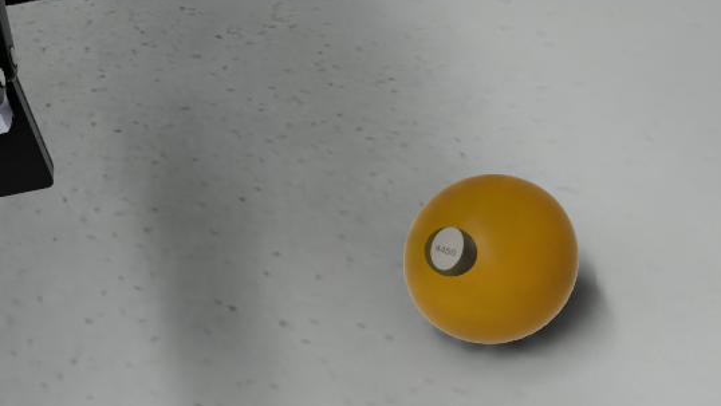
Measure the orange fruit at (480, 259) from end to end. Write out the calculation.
True size ≈ 5.9 cm
Edge pixels: (403, 259), (578, 259)
Apparent size = 578 - 403 = 175 px
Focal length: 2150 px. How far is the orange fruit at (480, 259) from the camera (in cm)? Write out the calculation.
Distance = focal length * true size / apparent size = 2150 * 5.9 / 175 = 72.5 cm
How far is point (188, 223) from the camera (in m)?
0.804
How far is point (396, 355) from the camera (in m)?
0.749
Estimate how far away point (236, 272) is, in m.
0.782
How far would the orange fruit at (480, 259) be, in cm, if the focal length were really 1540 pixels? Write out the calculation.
Distance = focal length * true size / apparent size = 1540 * 5.9 / 175 = 51.9 cm
